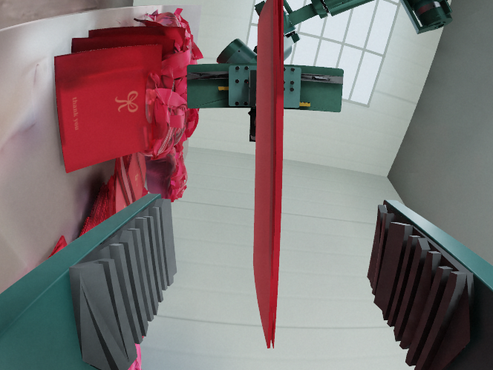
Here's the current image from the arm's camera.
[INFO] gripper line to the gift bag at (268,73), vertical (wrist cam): 4.8 cm up.
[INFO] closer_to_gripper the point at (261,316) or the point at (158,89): The point at (261,316).
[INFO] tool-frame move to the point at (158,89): 13.7 cm left, 7.5 cm up and 29.0 cm forward.
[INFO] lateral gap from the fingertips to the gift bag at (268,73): 0.1 cm left.
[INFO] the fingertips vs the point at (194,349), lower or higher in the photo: Higher.
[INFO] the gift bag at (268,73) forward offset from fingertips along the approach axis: 2.7 cm.
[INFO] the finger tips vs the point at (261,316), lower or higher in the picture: Higher.
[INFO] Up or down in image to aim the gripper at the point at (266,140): Up.
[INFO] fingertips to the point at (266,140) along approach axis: 3.2 cm.
